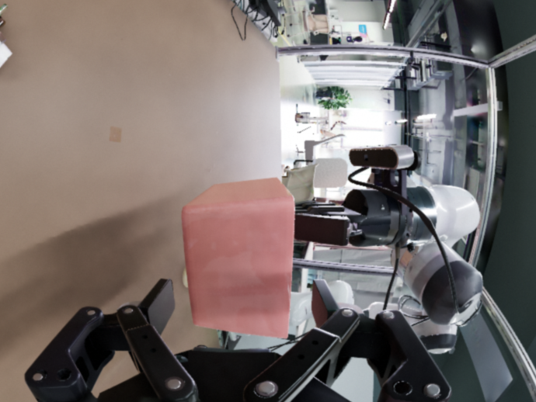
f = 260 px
The pink box at <245, 235> measures 2.8 inches across.
